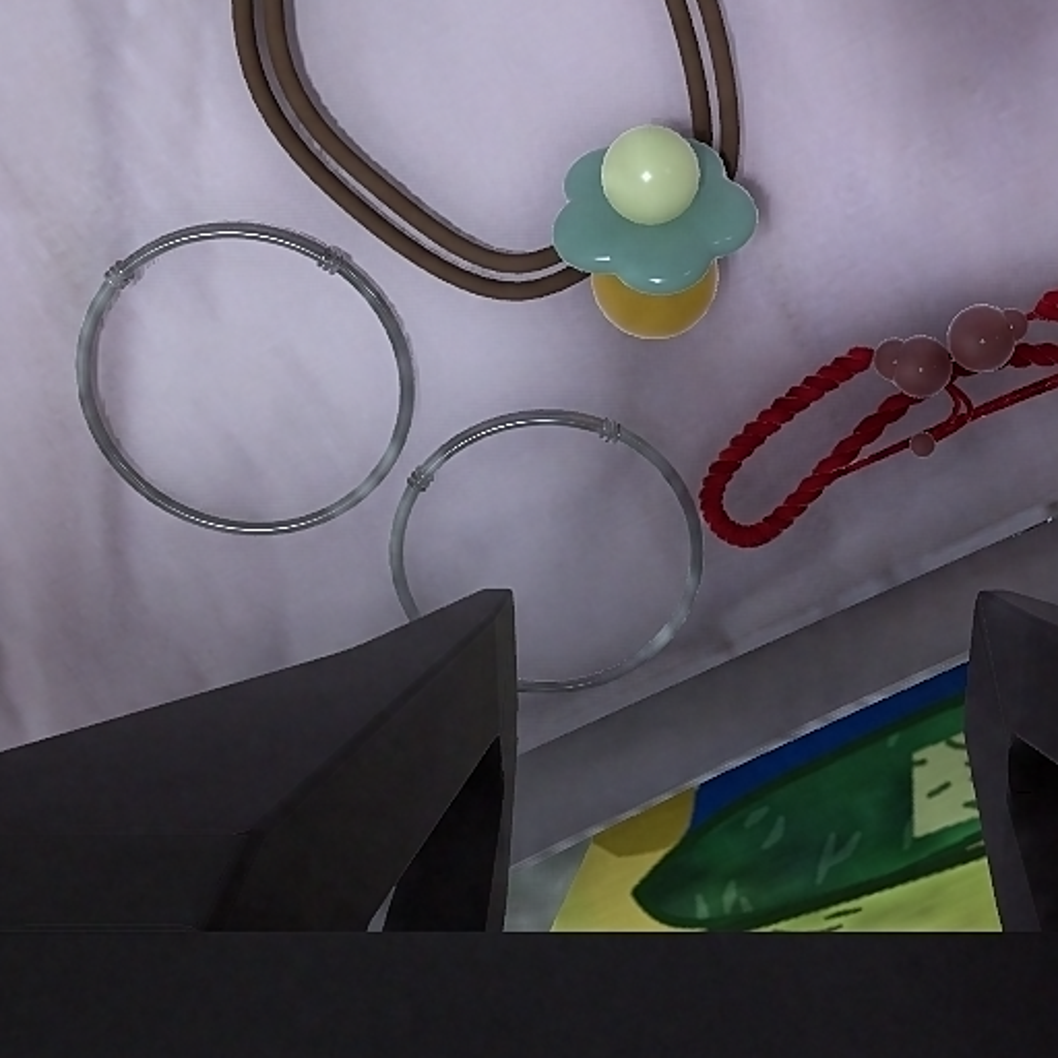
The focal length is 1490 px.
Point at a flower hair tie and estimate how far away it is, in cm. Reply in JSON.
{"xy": [649, 209], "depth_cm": 17.5}
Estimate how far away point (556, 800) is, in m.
0.207
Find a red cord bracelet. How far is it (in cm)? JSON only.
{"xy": [920, 358], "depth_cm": 20.0}
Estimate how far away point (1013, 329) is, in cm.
19.7
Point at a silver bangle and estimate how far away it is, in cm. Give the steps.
Location: (174, 238)
Opposite edges: (76, 378), (413, 378)
Size in pixels = 413 - 76 = 337 px
True size: about 4.6 cm
Distance = focal length * true size / size in pixels = 1490 * 4.6 / 337 = 20.3 cm
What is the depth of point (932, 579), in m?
0.214
